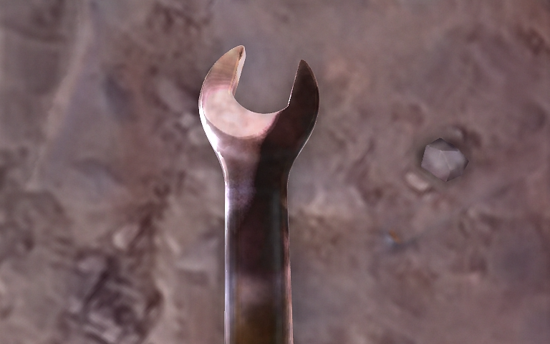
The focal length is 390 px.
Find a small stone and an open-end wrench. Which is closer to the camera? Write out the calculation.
Small stone: pixel (444, 160), depth ≈ 12.0 cm
Open-end wrench: pixel (262, 140), depth ≈ 9.3 cm
Depths: 9.3 < 12.0
Answer: open-end wrench
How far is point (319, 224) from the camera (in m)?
0.13
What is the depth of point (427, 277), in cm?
12.3
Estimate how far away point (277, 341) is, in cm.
8.5
